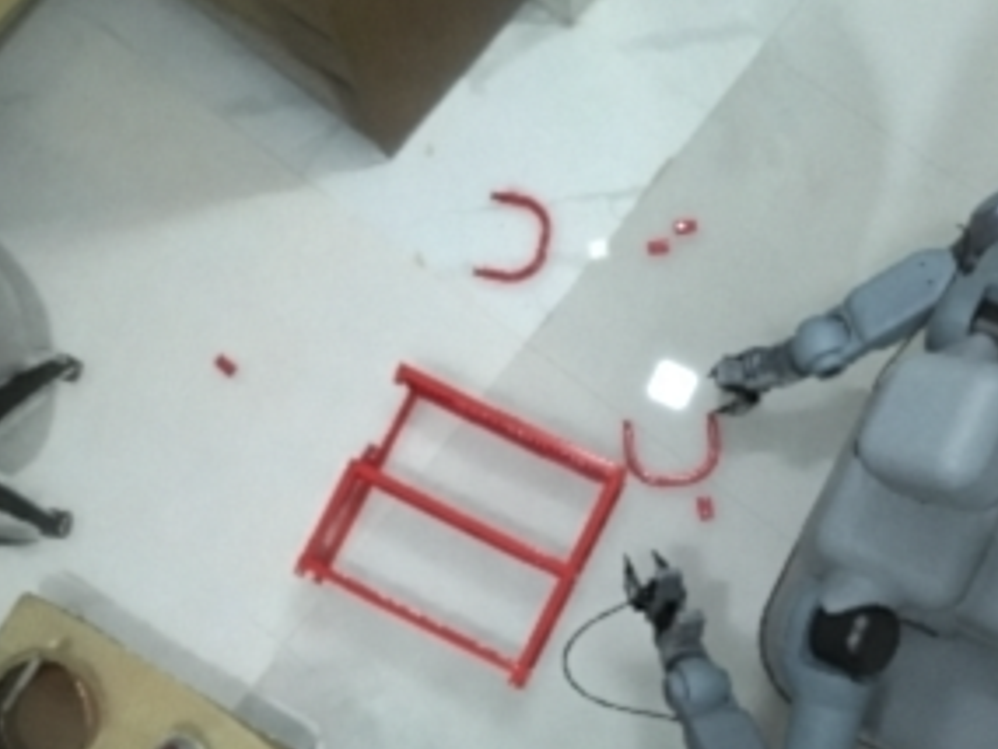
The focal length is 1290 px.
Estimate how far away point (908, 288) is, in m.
1.973
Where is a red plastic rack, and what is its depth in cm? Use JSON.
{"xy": [565, 582], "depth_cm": 222.4}
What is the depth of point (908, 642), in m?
2.067
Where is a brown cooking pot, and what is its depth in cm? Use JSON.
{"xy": [61, 726], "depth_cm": 218.9}
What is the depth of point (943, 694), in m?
2.049
